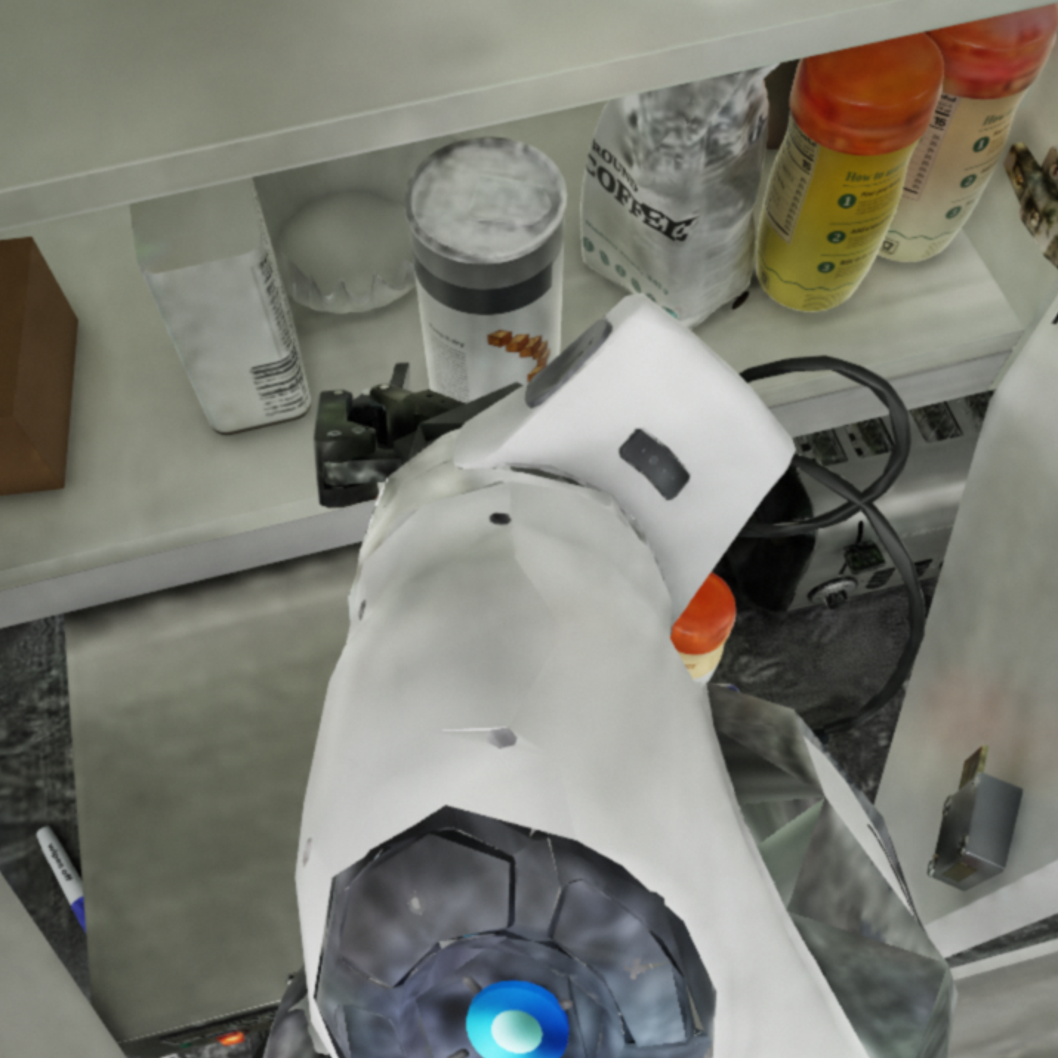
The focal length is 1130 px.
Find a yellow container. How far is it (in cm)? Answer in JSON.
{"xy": [817, 184], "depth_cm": 62.1}
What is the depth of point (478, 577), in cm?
24.3
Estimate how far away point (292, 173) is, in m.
0.766
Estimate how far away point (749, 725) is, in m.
0.260
